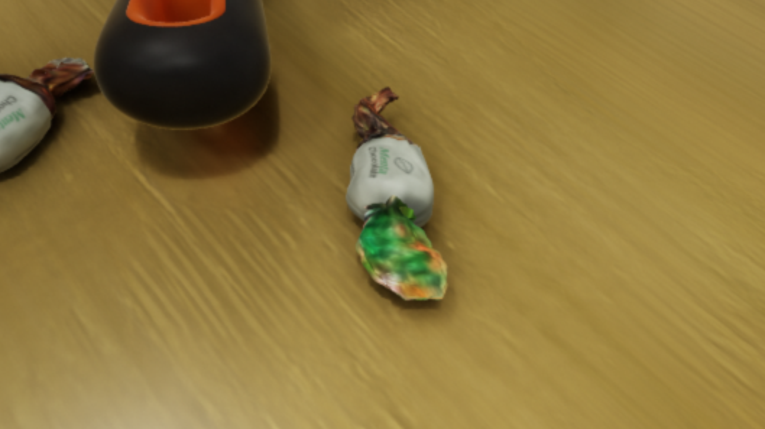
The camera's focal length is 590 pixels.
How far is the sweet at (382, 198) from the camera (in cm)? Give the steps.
Physical size ≈ 2.1 cm
Opposite edges: (348, 205), (433, 189)
Size in pixels = sqrt((433 - 348)^2 + (205 - 189)^2) = 86 px
Depth = focal length * physical size / size in pixels = 590 * 2.1 / 86 = 14.4 cm
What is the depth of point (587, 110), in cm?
19.1
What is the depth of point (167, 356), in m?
0.12
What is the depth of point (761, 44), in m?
0.23
